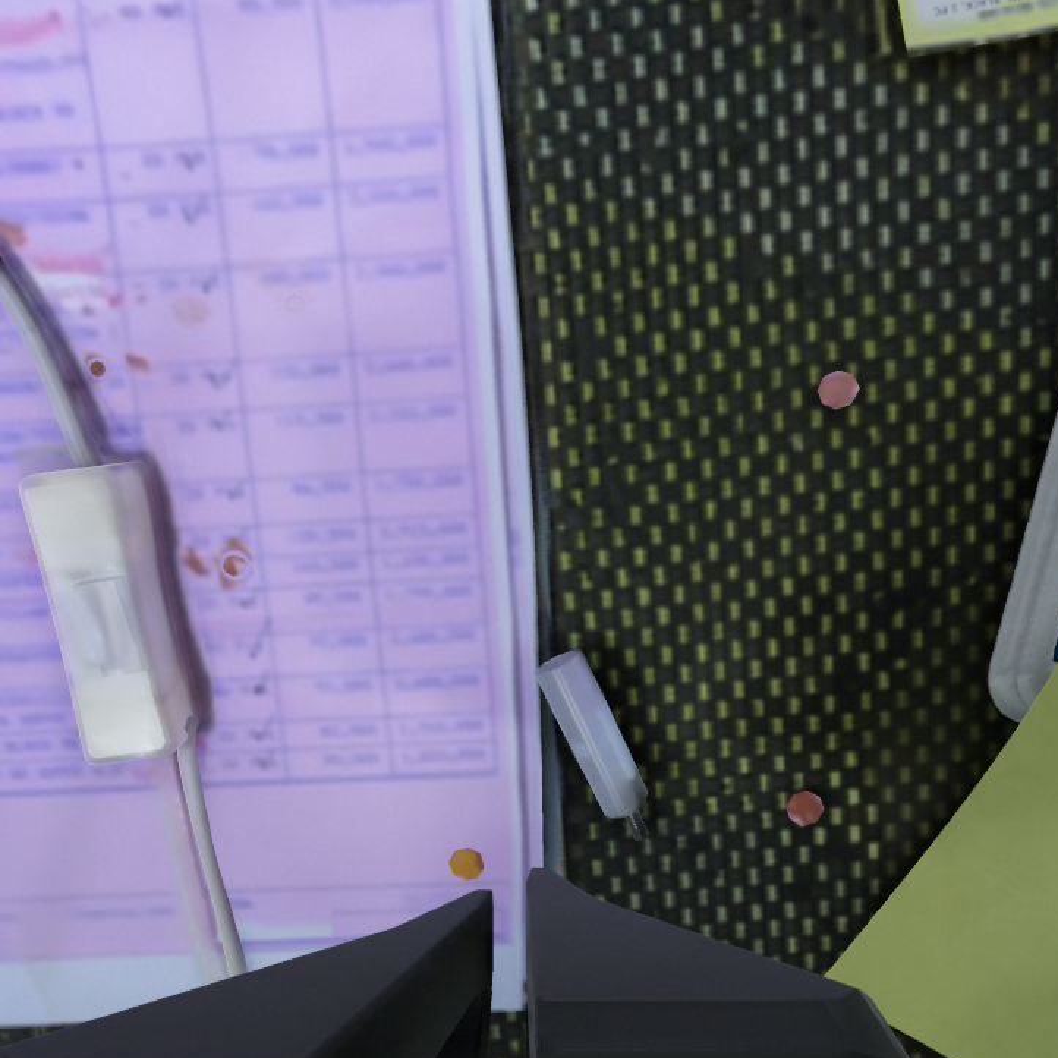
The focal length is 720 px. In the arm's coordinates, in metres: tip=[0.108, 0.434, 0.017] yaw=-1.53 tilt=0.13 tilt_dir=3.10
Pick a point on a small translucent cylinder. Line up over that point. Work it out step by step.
Small translucent cylinder: pixel (575, 698)
Going straight down, the gripper lands at: (532, 753)
Error right in the image ≈ 0.010 m
Error up in the image ≈ 0.017 m
Image right, in the arm's axes = (cos(yaw), sin(yaw)) = (cos(-1.53), sin(-1.53)) = (0.041, -0.999)
Image up, in the arm's axes = (-sin(yaw), cos(yaw)) = (0.999, 0.041)
Move = error right × image right + error up × image up = 0.010 × (0.041, -0.999) + 0.017 × (0.999, 0.041) = (0.017, -0.009) m
New position = tip + move = (0.108, 0.434) + (0.017, -0.009) = (0.125, 0.425) m
Distance to move = √(0.017² + (-0.009)²) = 0.019 m
Already lined up (within 0.02 m)? 0.019 < 0.02, so yes
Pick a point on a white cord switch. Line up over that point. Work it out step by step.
White cord switch: pixel (141, 693)
Going straight down, the gripper lands at: (532, 753)
Error right in the image ≈ -0.080 m
Error up in the image ≈ 0.017 m
Image right, in the arm's axes = (cos(yaw), sin(yaw)) = (cos(-1.53), sin(-1.53)) = (0.041, -0.999)
Image up, in the arm's axes = (-sin(yaw), cos(yaw)) = (0.999, 0.041)
Move = error right × image right + error up × image up = -0.080 × (0.041, -0.999) + 0.017 × (0.999, 0.041) = (0.014, 0.081) m
New position = tip + move = (0.108, 0.434) + (0.014, 0.081) = (0.122, 0.515) m
Distance to move = √(0.014² + 0.081²) = 0.082 m
Already lined up (within 0.02 m)? 0.082 ≥ 0.02, so no
